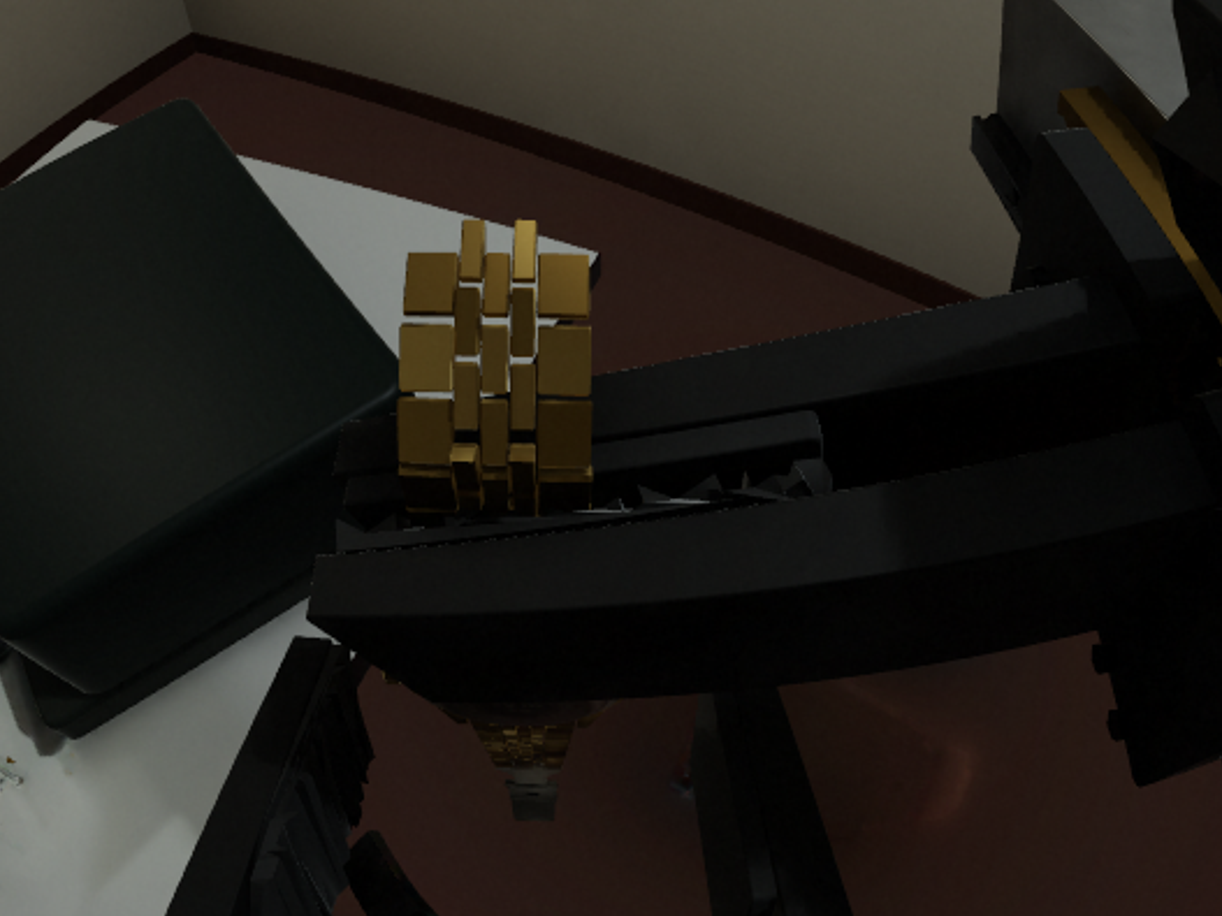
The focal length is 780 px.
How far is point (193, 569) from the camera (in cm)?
36.3
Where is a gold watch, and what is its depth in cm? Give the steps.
Pixel: (566, 485)
Endpoints: (399, 374), (590, 374)
Span in the image = 590 - 399 = 191 px
Physical span ≈ 1.5 cm
Distance = focal length × physical span / span in the image = 780 × 1.5 / 191 = 6.1 cm
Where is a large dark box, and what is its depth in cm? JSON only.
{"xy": [86, 281], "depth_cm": 45.2}
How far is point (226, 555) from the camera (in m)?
0.374
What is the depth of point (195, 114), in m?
0.580
